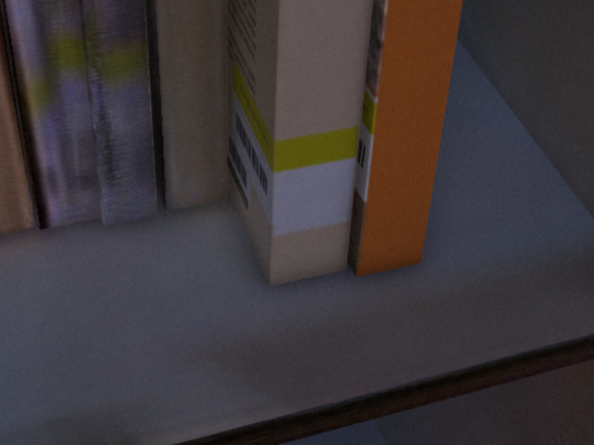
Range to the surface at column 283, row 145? Estimated at 32.7 cm.
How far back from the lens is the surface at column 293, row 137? 32.6 cm.
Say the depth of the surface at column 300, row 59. That's 30.7 cm.
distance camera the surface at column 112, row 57 Its depth is about 33.7 cm.
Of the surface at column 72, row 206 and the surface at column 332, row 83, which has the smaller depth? the surface at column 332, row 83
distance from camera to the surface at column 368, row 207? That's 35.1 cm.
